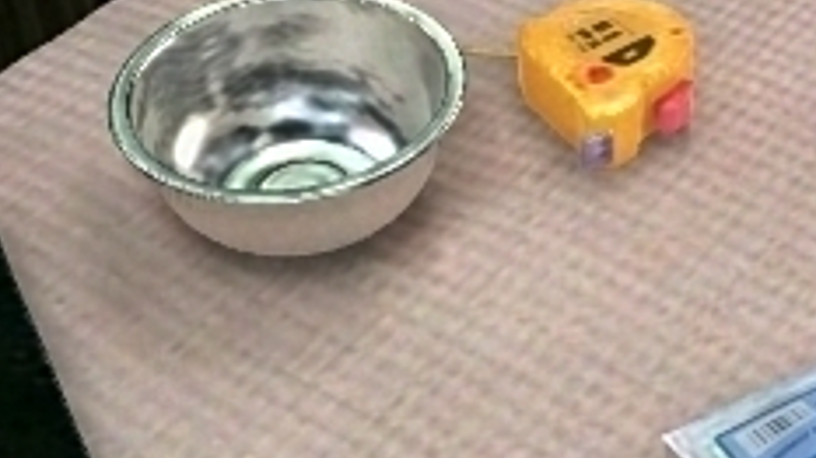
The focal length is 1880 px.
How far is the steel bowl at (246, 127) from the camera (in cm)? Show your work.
True size ≈ 12.9 cm
Edges: (108, 118), (455, 118)
Apparent size = 455 − 108 = 347 px
Depth = focal length × true size ÷ apparent size = 1880 × 12.9 ÷ 347 = 69.9 cm
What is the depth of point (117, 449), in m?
0.645
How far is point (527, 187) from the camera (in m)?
0.746
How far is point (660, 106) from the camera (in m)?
0.750
